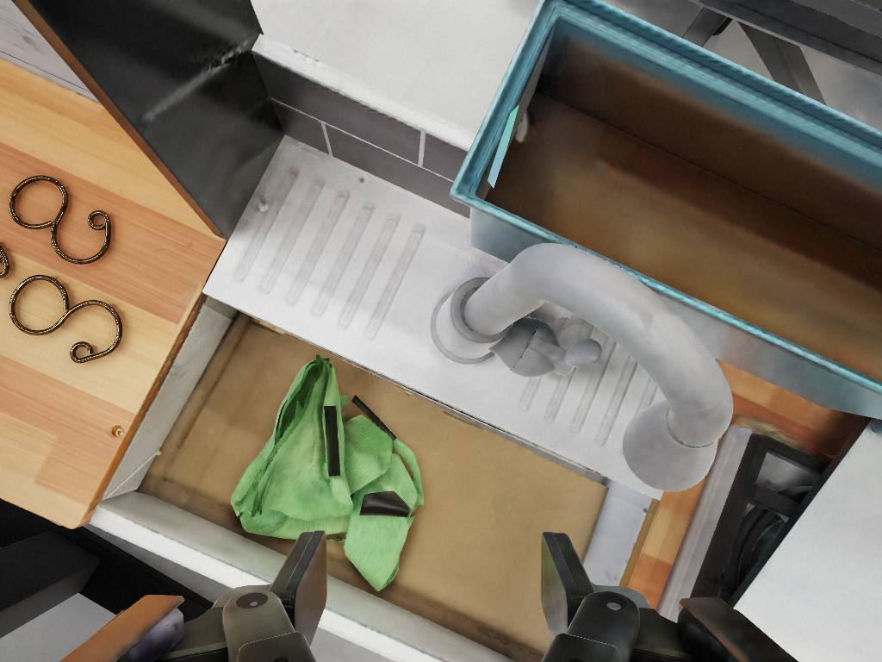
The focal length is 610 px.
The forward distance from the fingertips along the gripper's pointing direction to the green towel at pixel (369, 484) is 279 mm.
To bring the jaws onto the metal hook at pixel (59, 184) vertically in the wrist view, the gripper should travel 144 mm up.
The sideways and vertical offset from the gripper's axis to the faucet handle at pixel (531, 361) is 53 mm to the right and 38 mm up.
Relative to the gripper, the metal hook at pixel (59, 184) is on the left.
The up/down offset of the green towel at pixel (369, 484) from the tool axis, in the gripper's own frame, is 69 mm down.
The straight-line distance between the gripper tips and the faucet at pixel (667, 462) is 111 mm.
